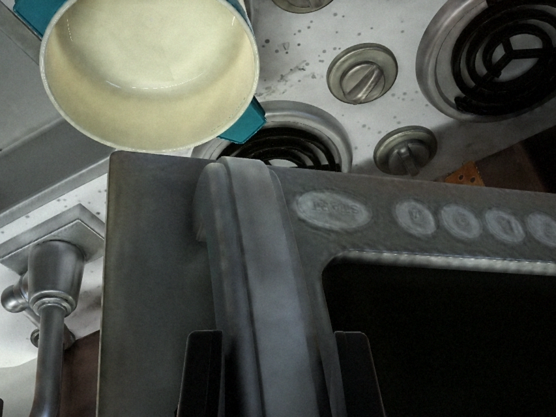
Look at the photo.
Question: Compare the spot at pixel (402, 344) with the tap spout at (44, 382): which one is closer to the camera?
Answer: The spot at pixel (402, 344)

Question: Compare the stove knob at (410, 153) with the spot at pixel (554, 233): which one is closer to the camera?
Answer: The spot at pixel (554, 233)

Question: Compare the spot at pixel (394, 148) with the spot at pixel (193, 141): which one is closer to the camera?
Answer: The spot at pixel (193, 141)

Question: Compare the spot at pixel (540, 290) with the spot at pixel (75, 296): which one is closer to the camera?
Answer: The spot at pixel (540, 290)

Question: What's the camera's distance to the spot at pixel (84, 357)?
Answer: About 69.9 cm

